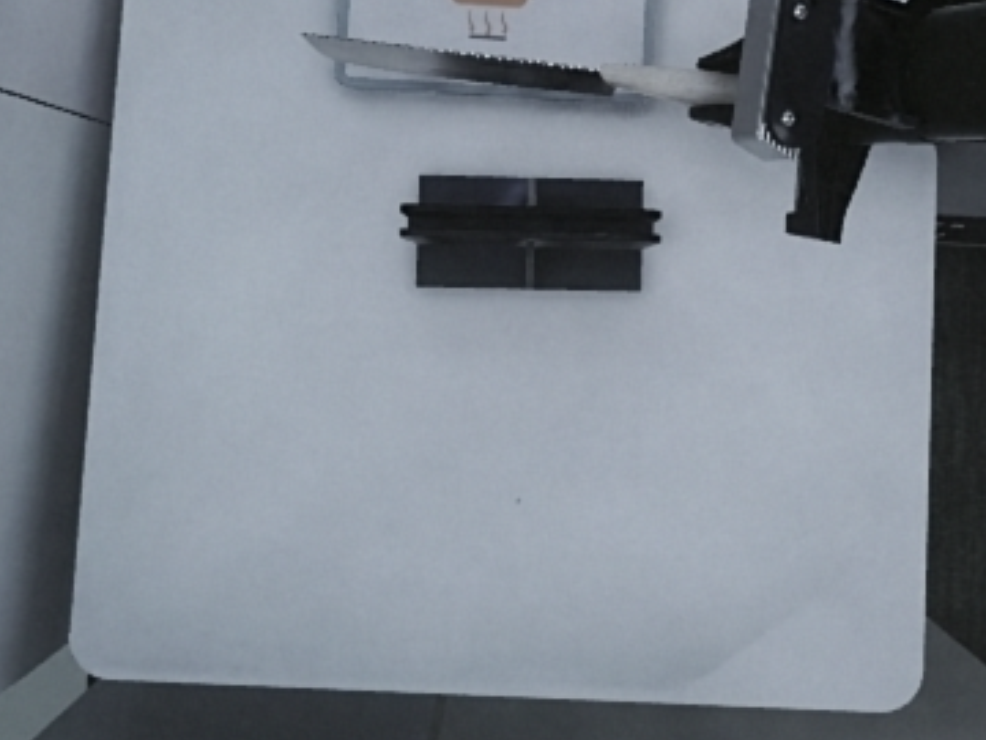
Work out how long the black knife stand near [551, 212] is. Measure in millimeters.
About 155 millimetres.
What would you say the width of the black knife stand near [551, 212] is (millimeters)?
Around 77 millimetres across.
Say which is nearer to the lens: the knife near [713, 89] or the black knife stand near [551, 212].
The knife, it seems.
